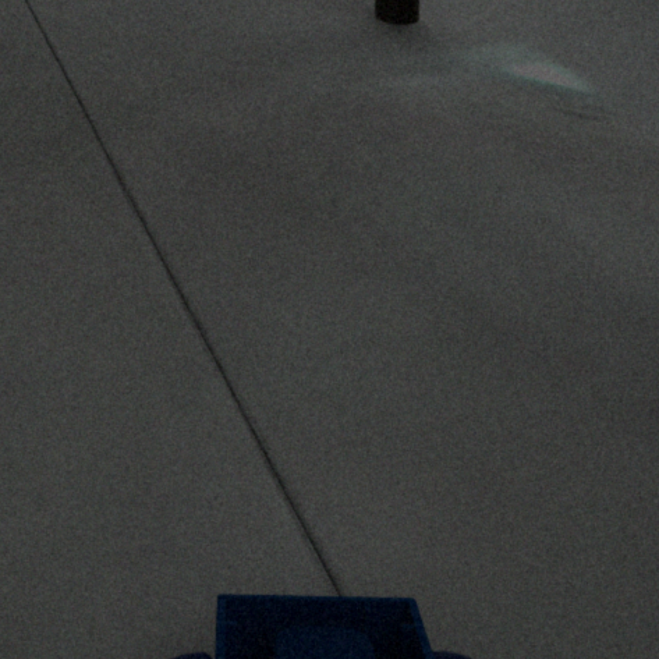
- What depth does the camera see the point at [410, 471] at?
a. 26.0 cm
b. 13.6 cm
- a.
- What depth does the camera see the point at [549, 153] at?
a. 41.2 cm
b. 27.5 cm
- a.
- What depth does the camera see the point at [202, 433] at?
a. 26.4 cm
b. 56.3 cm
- a.
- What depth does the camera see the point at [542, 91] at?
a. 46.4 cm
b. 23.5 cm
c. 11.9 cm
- a.
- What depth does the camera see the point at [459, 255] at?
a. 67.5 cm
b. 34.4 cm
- b.
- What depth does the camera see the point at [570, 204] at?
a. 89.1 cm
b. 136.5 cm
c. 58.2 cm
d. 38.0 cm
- d.
